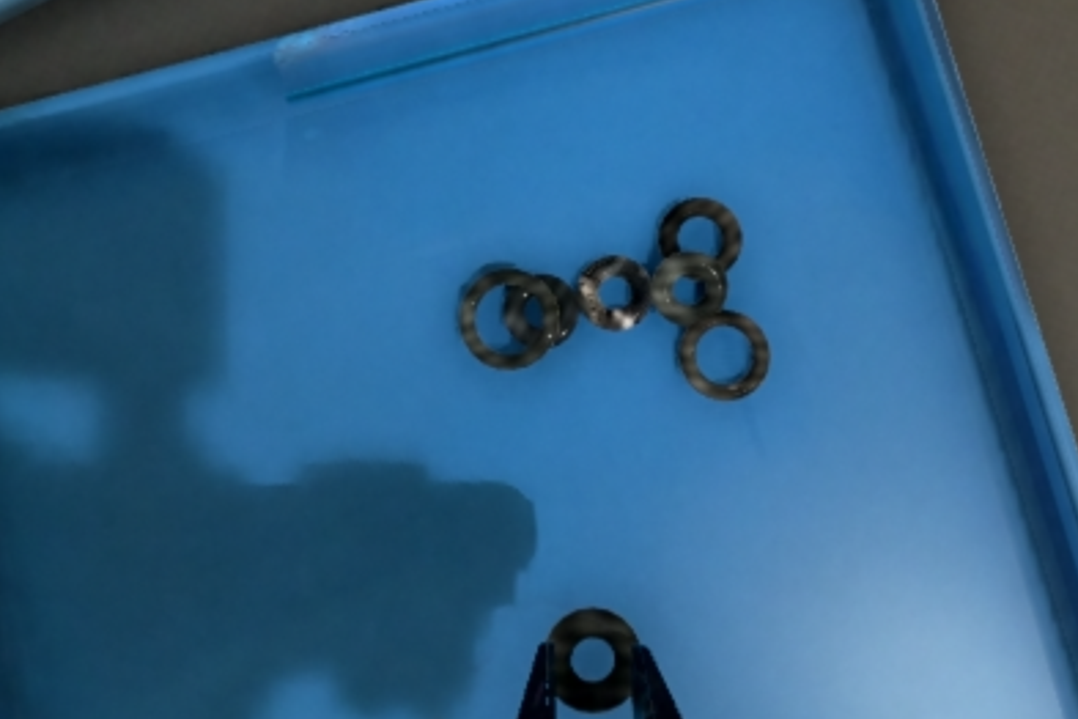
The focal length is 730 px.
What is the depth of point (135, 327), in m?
0.142
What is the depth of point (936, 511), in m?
0.139
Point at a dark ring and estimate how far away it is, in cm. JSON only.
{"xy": [725, 391], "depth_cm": 13.8}
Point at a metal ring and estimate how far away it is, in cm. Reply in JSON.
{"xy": [580, 627], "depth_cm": 10.6}
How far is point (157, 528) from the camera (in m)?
0.138
